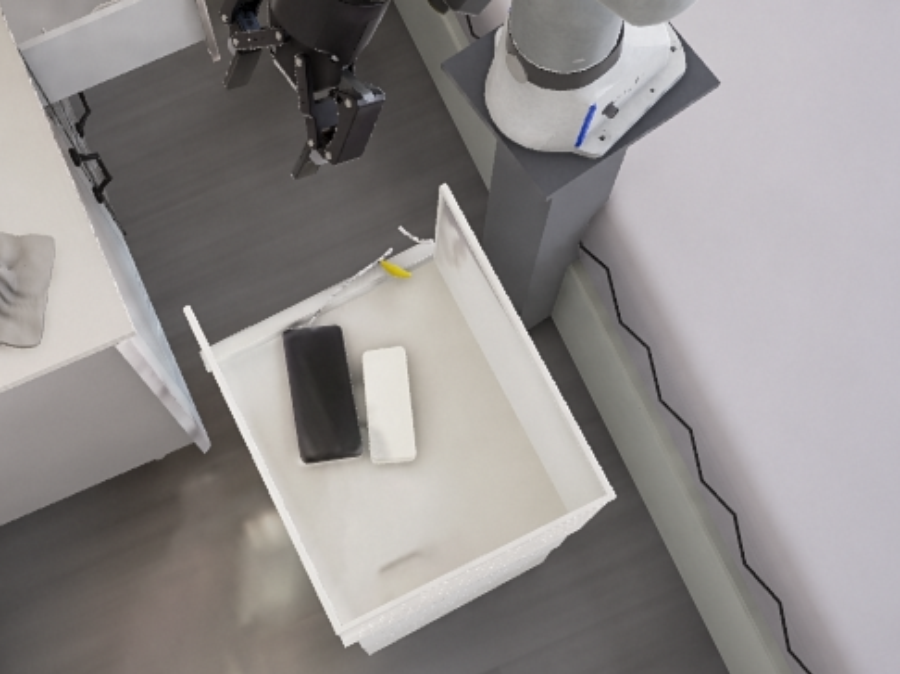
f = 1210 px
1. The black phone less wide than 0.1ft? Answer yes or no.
no
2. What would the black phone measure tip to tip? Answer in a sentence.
My estimate is 0.6ft.
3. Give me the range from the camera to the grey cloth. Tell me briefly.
Maybe 4.4ft.
